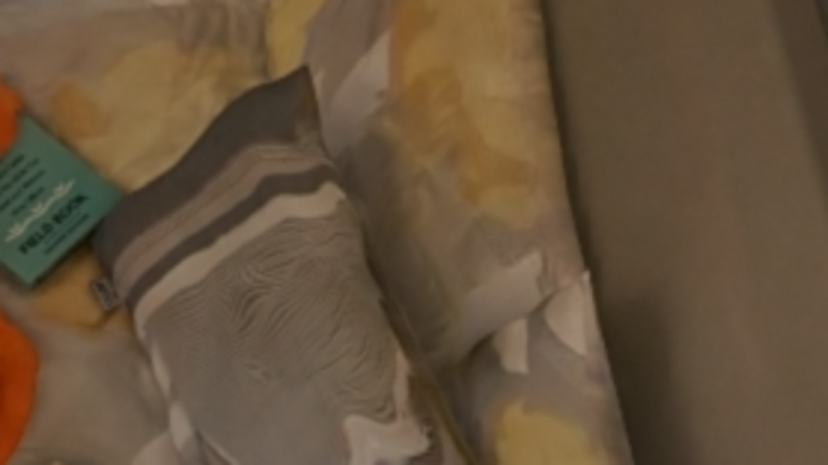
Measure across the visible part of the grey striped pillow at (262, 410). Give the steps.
Actual size: about 30.1 cm
Opposite edges: (173, 449), (419, 343)
Size in pixels = sqrt((419 - 173)^2 + (449 - 343)^2) = 268 px
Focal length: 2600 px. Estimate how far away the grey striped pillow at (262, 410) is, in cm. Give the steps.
Depth = focal length * actual size / size in pixels = 2600 * 30.1 / 268 = 292.0 cm
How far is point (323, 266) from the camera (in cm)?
284.4
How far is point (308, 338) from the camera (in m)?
2.817
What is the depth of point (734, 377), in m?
2.637
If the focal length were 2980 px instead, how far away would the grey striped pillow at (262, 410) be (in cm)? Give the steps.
Depth = focal length * actual size / size in pixels = 2980 * 30.1 / 268 = 334.7 cm
